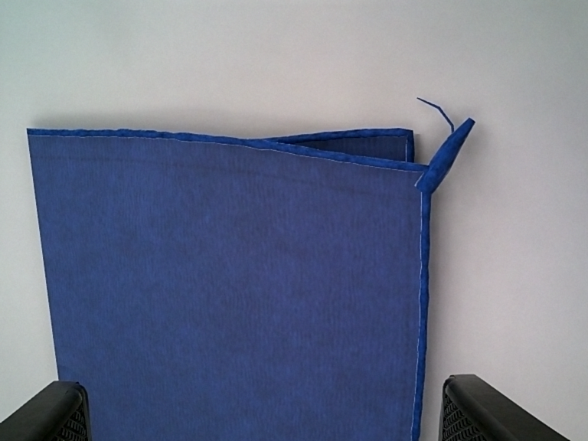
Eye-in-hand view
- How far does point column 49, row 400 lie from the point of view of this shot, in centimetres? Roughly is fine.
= 11
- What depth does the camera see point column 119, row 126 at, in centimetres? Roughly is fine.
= 21
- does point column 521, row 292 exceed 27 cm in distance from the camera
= No
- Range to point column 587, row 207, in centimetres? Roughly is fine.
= 16
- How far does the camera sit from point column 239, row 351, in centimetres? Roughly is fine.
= 21
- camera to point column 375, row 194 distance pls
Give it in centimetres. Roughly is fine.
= 17
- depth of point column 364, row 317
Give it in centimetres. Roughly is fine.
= 18
